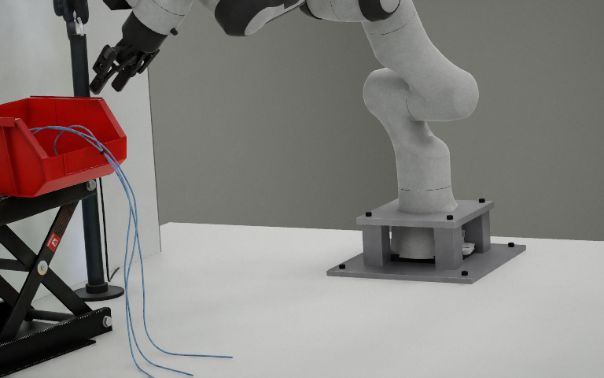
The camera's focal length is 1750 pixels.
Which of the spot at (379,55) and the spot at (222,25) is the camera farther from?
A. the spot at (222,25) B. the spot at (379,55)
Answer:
B
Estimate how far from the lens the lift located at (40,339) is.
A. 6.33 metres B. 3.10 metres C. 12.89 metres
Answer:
B
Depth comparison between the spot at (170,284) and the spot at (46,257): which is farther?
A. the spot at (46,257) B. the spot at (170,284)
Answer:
B
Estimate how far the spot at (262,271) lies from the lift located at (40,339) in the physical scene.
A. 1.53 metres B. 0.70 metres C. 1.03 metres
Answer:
B
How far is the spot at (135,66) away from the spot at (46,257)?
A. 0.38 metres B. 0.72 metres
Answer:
A
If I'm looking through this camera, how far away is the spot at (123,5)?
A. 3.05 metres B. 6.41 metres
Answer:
A
